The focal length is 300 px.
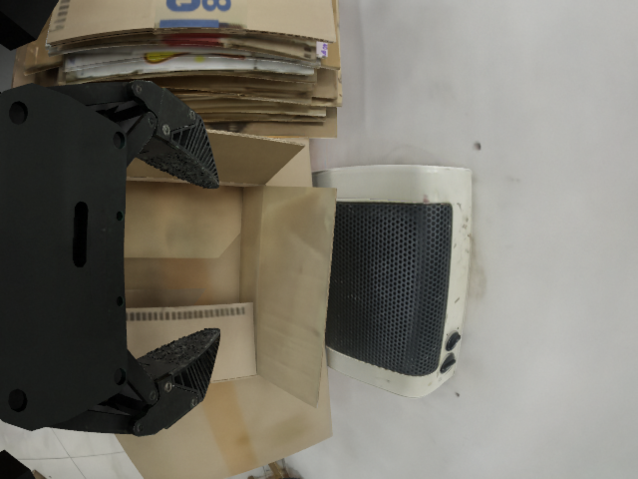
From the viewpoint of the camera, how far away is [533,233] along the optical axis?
0.308m

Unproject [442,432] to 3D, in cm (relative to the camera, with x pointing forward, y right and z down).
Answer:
(46.3, 24.1, 37.8)

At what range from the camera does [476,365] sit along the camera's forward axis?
0.399 metres

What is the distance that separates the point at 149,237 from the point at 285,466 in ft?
5.939

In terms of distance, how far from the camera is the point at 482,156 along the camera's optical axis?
0.356m

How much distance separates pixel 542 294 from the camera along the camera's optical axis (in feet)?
0.990

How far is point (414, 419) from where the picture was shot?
53.0 cm

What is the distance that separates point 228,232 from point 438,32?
17.47 inches

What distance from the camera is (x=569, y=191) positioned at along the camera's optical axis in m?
0.257

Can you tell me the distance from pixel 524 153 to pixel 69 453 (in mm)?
1937

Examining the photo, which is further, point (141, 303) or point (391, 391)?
point (391, 391)

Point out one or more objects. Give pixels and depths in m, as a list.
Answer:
- flat cardboard box (136, 66): 0.224 m

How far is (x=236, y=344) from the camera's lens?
1.117ft

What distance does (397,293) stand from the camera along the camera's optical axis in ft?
1.288

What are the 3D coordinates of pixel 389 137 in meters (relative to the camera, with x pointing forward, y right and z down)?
(0.505, 0.127, -0.184)

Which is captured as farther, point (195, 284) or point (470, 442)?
point (470, 442)

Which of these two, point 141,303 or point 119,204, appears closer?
point 119,204

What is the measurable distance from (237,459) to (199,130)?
0.563 m
